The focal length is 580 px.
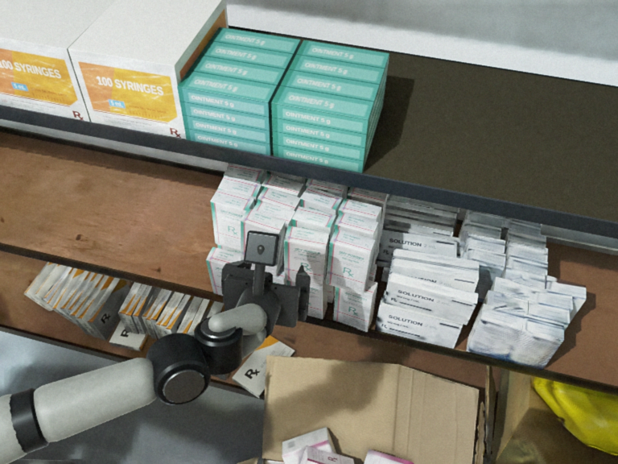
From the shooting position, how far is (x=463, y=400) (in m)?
1.160

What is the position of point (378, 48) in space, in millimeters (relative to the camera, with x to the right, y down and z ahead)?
(121, -318, 1015)

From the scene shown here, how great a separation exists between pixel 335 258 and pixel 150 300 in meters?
0.672

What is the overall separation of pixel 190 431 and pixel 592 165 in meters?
1.314

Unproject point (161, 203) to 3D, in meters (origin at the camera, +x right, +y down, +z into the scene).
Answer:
(-0.324, -0.063, 1.281)

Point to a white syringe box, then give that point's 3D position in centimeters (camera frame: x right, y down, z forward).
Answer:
(158, 52), at (-20.0, -23.7, 77.2)

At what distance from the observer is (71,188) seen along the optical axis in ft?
4.291

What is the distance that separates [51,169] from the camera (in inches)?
53.04

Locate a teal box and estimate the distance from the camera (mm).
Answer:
(309, 101), 757 mm

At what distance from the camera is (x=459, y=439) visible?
1.161 meters

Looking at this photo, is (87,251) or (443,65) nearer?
(443,65)

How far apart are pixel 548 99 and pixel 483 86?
0.103 metres

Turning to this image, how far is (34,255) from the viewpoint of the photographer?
1186 millimetres

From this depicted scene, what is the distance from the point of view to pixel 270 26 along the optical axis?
1048 millimetres

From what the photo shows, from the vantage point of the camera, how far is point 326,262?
984 mm

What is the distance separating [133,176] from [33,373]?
0.848 m

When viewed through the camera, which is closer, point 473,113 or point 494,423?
point 473,113

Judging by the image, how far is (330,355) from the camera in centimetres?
144.7

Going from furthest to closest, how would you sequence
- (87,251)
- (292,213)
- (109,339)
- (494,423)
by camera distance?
(109,339), (494,423), (87,251), (292,213)
